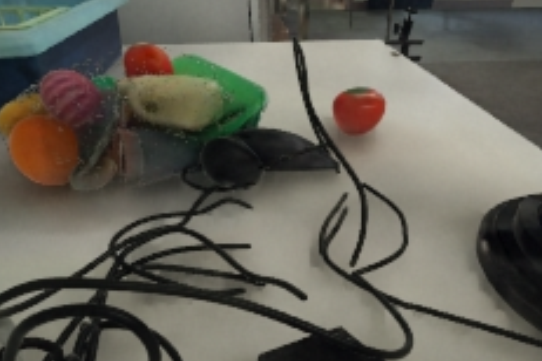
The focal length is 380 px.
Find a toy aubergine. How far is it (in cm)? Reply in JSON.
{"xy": [242, 160], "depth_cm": 31.5}
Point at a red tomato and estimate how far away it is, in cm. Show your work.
Location: (369, 111)
Edge pixels: (333, 111), (384, 111)
Size in the image = 384 − 333 = 51 px
Actual size ≈ 5.5 cm
Distance = focal length × actual size ÷ size in the image = 380 × 5.5 ÷ 51 = 41.0 cm
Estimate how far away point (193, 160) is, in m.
0.34
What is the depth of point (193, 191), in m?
0.34
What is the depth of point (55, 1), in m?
0.65
